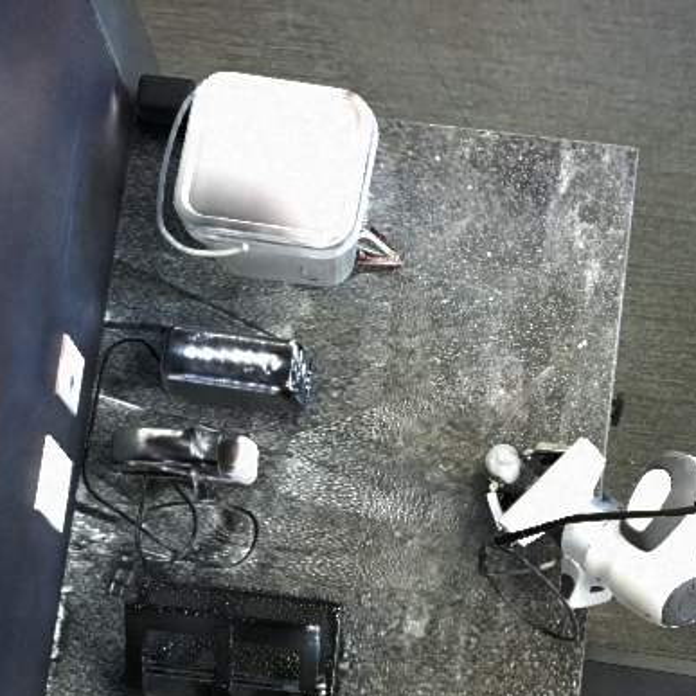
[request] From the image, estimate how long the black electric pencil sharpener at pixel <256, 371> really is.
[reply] It's about 18 centimeters long.
